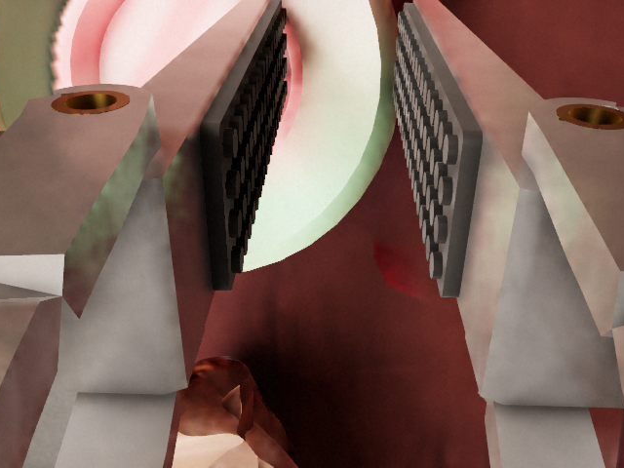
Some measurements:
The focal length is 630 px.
* **Euclidean the surface at (x=193, y=413)–the surface at (x=273, y=235):** 0.10 m
* **the surface at (x=215, y=100)/the surface at (x=273, y=235) closer to camera:** the surface at (x=215, y=100)
* **camera distance the surface at (x=193, y=413) minus the surface at (x=148, y=40):** 0.08 m
* **viewer distance to the surface at (x=122, y=40):** 0.14 m
